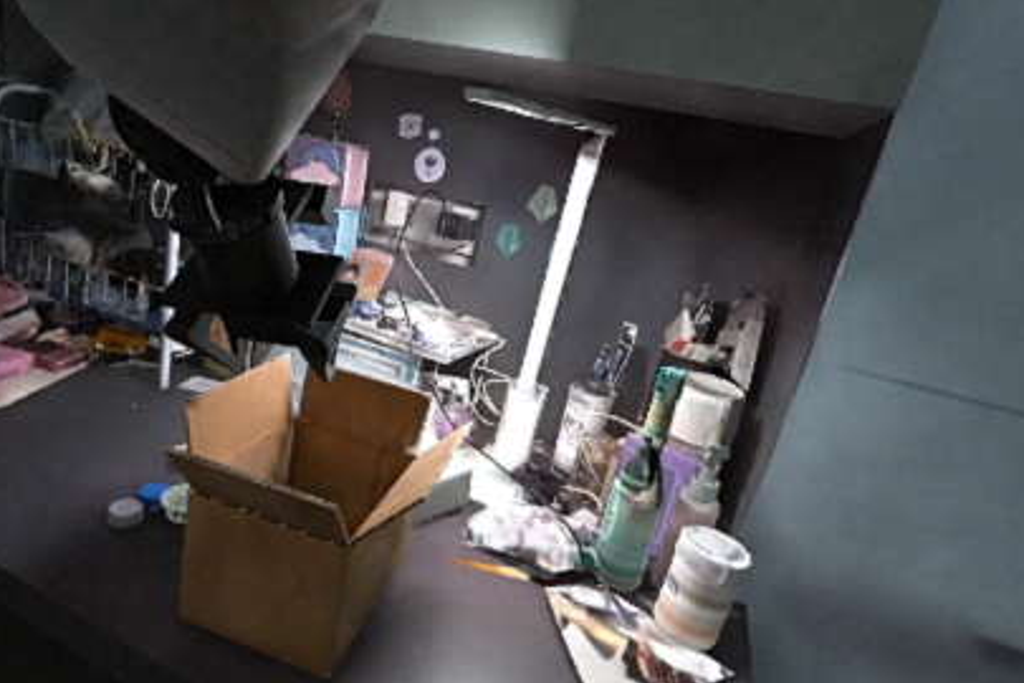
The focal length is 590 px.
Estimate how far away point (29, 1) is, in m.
0.183
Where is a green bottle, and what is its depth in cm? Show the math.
Position in the image: (623, 532)
Edge pixels: (611, 589), (665, 400)
Span in the image = √((665 − 611)² + (589 − 400)²) = 197 px
Actual span ≈ 21.0 cm
Distance = focal length × actual span / span in the image = 590 × 21.0 / 197 = 62.9 cm
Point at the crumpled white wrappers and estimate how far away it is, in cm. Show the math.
Position in the image: (527, 529)
Edge pixels: (479, 513), (599, 561)
Span in the image = √((599 − 479)² + (561 − 513)²) = 129 px
Actual span ≈ 14.0 cm
Distance = focal length × actual span / span in the image = 590 × 14.0 / 129 = 64.0 cm
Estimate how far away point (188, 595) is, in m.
0.472
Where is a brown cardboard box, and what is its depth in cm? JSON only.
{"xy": [302, 481], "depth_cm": 60.9}
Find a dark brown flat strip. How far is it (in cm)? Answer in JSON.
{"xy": [673, 676], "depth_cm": 50.0}
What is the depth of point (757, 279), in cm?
78.4
